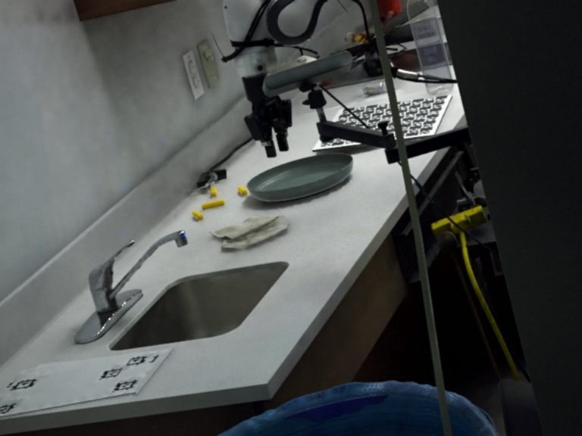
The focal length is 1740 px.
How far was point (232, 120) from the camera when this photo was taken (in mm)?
4493

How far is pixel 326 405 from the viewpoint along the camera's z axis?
9.136 feet

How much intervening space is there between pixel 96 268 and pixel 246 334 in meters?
0.418

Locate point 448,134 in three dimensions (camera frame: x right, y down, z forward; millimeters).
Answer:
(277, -147, 3067)

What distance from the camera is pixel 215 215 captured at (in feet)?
12.856

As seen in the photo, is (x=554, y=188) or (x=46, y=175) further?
(x=46, y=175)

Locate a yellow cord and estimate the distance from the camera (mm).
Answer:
(467, 268), 3453 mm

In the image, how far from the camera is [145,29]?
4.122 metres

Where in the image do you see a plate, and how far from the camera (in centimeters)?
[296, 180], 400.2 centimeters

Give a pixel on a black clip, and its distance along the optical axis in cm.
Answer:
(209, 175), 420.0 cm

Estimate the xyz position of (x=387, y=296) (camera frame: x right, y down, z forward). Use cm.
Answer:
(19.5, 15.9, 352.6)

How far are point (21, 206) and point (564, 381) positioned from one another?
1.694 m

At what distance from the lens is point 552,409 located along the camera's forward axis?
6.599 ft

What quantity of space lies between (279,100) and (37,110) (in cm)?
50.0

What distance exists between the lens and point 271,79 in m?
3.247

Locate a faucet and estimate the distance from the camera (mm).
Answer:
(98,322), 3316 mm

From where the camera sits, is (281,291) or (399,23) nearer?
(281,291)

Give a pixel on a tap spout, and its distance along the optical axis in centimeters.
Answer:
(108,297), 335.4 centimeters

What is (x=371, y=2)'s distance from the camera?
191.6 cm

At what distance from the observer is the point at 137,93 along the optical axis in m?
4.024

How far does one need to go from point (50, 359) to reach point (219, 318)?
432mm

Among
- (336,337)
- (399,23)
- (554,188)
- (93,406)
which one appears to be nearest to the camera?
(554,188)

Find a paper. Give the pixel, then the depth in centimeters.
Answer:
(116, 377), 302.9 centimeters
